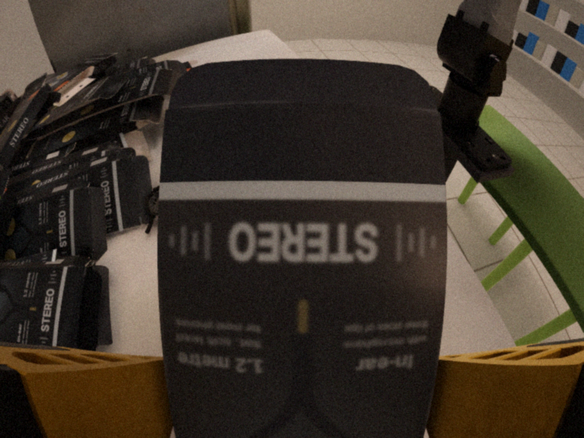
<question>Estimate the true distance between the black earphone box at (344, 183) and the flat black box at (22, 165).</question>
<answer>approximately 0.40 m</answer>
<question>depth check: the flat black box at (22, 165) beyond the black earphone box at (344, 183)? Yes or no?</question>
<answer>yes</answer>
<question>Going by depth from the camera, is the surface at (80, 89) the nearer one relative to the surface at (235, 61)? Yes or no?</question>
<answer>no</answer>
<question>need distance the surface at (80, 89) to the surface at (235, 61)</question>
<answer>approximately 0.40 m</answer>
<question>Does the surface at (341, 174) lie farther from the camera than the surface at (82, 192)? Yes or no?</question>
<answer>no</answer>
